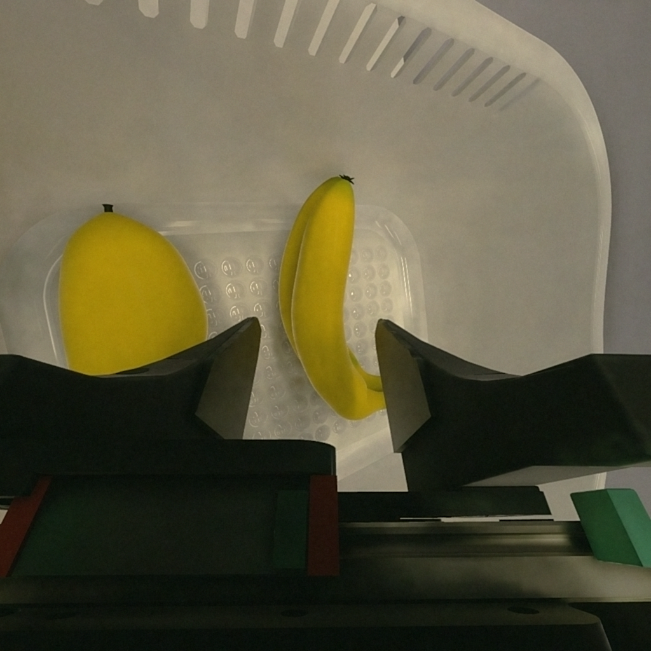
[request] Is the camera closer to the yellow fake bananas at column 304, row 274 than to the spot at column 341, row 618?
(A) Yes (B) No
[reply] (B) No
[request] how far apart the spot at column 409, row 419 and the yellow fake bananas at column 304, row 274
(A) 3.6in (B) 2.2in (C) 1.3in
[reply] (A) 3.6in
[request] Now determine: the spot at column 164, row 416 or the spot at column 409, row 419, which is farther from the camera?
(A) the spot at column 164, row 416 (B) the spot at column 409, row 419
[reply] (B) the spot at column 409, row 419
[request] Find which of the spot at column 316, row 147 and the spot at column 511, row 349 lies farther from the camera.
(A) the spot at column 511, row 349 (B) the spot at column 316, row 147
[reply] (A) the spot at column 511, row 349
[request] Which is more close to camera, the spot at column 507, row 487 or the spot at column 358, row 319?
(A) the spot at column 507, row 487 (B) the spot at column 358, row 319
[reply] (A) the spot at column 507, row 487
[request] Between the spot at column 164, row 416 and the spot at column 511, row 349, how far is it?
(A) 20.1in (B) 9.5in
[reply] (B) 9.5in
[request] What's the 3D distance the spot at column 341, row 618 to the spot at column 316, row 147?
(A) 13.4in (B) 3.3in (C) 1.7in (D) 6.7in
[reply] (D) 6.7in
